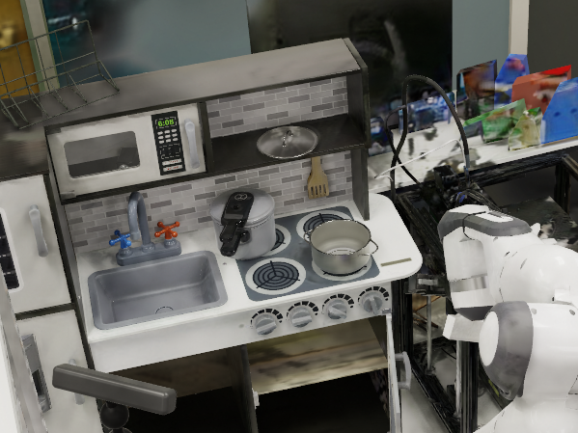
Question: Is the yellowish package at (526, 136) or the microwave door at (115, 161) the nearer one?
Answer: the microwave door

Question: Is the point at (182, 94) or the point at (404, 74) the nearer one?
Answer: the point at (182, 94)

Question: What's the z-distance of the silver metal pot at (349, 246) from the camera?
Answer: 2.38 meters

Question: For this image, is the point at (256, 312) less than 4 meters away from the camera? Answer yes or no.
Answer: yes

